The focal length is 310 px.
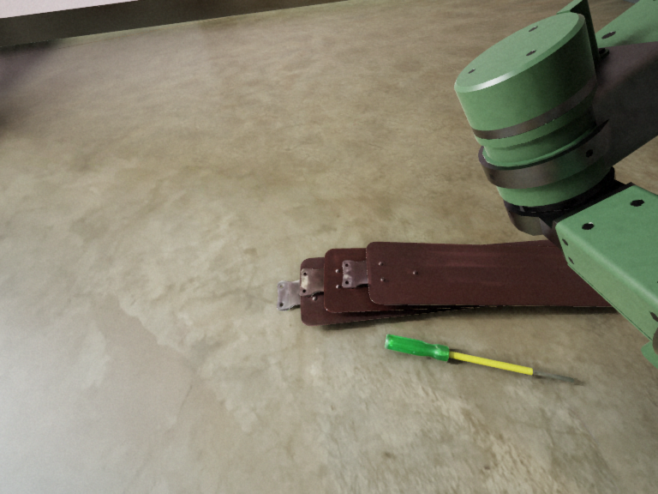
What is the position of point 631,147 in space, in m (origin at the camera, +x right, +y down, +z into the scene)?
(0.170, -0.056, 0.176)

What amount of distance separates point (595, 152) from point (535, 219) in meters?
0.050

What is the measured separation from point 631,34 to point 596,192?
0.289ft

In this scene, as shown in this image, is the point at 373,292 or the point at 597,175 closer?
the point at 597,175

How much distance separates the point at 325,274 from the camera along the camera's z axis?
50.0cm

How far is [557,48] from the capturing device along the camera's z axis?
5.64 inches

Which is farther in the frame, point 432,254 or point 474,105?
point 432,254

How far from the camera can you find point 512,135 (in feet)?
0.564

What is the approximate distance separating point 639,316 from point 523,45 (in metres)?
0.147

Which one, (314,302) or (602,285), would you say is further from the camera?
(314,302)

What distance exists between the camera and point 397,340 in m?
0.418

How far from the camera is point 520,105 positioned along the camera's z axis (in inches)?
6.26

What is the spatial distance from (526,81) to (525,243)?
44.8 cm

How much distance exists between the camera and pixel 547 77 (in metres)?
0.149

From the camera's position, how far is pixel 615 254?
15.1cm

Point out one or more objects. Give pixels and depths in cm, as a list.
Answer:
- green handled screwdriver (435,351): 40.5 cm
- fan blade (451,283): 46.1 cm

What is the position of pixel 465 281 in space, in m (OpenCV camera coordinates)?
(0.202, 0.051, 0.463)

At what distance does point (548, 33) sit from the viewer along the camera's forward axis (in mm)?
157
